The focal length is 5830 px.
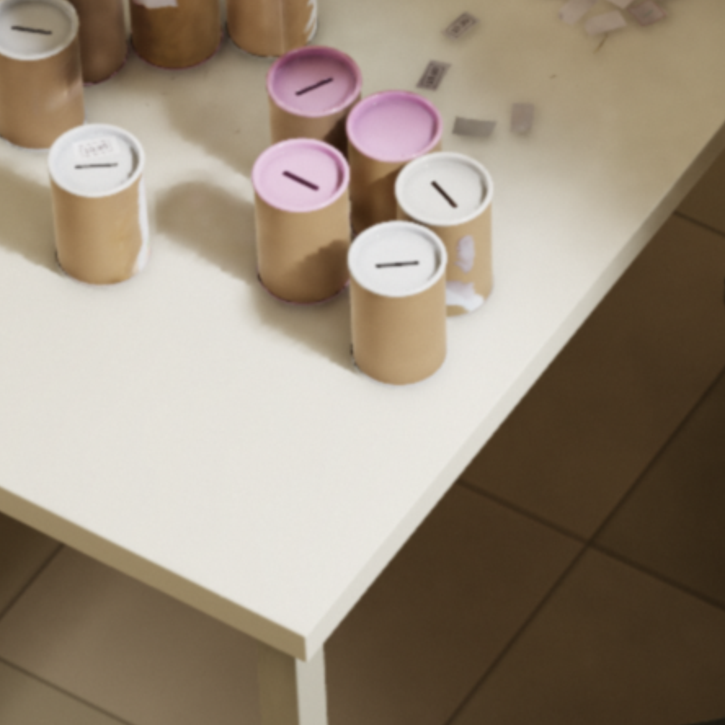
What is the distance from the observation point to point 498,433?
5.268 meters

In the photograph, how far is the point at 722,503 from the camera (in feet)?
17.083

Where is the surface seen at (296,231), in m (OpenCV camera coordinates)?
(-0.049, -0.097, 4.299)

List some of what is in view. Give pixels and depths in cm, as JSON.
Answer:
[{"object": "brown tube", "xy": [309, 276], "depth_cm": 433.8}, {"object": "white lid tube", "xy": [268, 5], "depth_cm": 448.4}]

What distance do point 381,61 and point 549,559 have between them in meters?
0.779

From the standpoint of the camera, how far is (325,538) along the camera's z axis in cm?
421.6

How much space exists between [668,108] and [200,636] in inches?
33.97

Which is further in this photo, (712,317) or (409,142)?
(712,317)

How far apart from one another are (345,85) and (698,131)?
289 mm

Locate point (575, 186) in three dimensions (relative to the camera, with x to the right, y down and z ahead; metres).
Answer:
(0.162, -0.134, 4.433)

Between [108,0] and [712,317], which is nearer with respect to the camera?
[108,0]

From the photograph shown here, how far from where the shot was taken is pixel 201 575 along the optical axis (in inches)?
165.22

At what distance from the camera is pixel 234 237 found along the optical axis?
440.9cm

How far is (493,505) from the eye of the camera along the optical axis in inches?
205.24

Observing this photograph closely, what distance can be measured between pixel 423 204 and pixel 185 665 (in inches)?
36.31

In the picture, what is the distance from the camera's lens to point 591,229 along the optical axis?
4.404m

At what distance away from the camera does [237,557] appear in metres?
4.206

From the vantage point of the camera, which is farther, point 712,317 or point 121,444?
point 712,317
